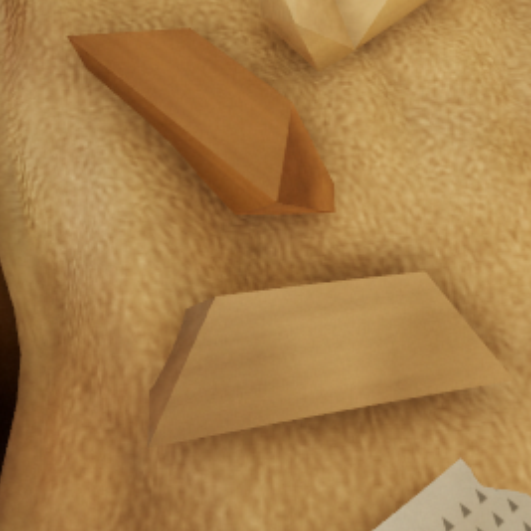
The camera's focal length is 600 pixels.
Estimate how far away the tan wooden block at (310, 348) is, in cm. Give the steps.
Physical span ≈ 5.2 cm
Edge pixels: (159, 376), (464, 320)
Span in the image = √((464 − 159)² + (376 − 320)²) = 310 px
Distance from the camera = focal length × physical span / span in the image = 600 × 5.2 / 310 = 10.1 cm
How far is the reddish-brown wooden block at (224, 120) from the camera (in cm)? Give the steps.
Physical span ≈ 5.7 cm
Edge pixels: (133, 31), (319, 212)
Span in the image = √((319 − 133)² + (212 − 31)²) = 260 px
Distance from the camera = focal length × physical span / span in the image = 600 × 5.7 / 260 = 13.2 cm
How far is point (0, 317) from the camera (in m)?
0.121
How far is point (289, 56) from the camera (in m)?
0.146
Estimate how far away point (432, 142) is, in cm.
13.9
